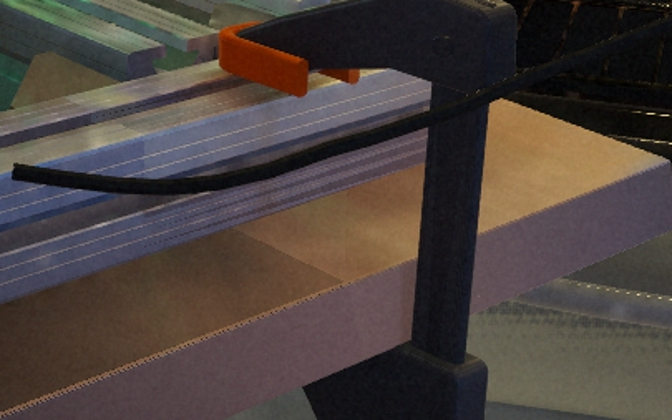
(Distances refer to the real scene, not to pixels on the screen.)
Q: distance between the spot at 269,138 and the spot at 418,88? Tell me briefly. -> About 2.6 in.
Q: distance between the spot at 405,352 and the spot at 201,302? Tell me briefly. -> About 2.8 in.
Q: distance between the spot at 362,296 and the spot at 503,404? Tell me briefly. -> About 34.2 in.
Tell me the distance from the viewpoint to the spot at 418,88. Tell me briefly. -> Close to 23.3 in.
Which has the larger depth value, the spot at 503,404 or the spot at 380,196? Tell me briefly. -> Probably the spot at 503,404.
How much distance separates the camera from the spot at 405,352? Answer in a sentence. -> It's roughly 21.4 in from the lens.
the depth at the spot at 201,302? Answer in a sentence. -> I'd say 19.8 in.
